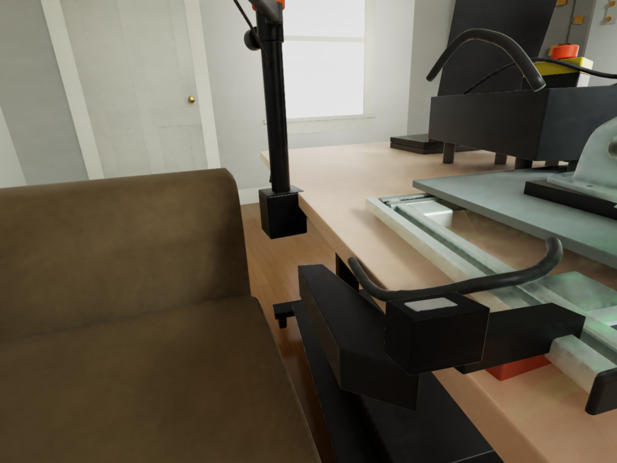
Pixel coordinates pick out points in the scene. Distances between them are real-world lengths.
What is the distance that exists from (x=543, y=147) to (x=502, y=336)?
0.390 metres

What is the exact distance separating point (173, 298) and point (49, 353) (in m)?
0.241

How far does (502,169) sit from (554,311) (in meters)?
0.596

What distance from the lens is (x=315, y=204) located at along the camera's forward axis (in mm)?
497

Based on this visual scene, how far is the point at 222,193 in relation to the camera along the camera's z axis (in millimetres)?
766

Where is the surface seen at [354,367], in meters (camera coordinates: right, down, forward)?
(0.030, 0.089, 0.221)

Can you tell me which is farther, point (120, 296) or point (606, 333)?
point (120, 296)

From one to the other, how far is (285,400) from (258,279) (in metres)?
1.314

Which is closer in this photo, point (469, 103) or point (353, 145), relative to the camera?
point (469, 103)

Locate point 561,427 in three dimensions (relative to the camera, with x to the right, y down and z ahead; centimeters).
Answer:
(10.9, 8.5, 14.6)

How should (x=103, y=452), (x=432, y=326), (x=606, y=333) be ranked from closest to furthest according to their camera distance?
(x=432, y=326), (x=606, y=333), (x=103, y=452)

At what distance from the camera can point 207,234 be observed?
2.504 ft

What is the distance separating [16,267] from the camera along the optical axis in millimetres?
664

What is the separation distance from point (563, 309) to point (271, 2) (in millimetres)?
459

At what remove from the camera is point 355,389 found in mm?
227

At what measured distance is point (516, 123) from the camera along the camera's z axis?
1.570ft

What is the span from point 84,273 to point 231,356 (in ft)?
1.221

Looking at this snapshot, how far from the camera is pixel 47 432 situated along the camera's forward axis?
1.539 feet

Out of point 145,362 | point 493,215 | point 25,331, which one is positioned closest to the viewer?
point 493,215

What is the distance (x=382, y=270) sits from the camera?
29.0cm

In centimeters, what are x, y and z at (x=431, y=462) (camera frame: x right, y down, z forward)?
(23.6, 44.4, 64.6)

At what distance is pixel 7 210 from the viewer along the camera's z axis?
654mm
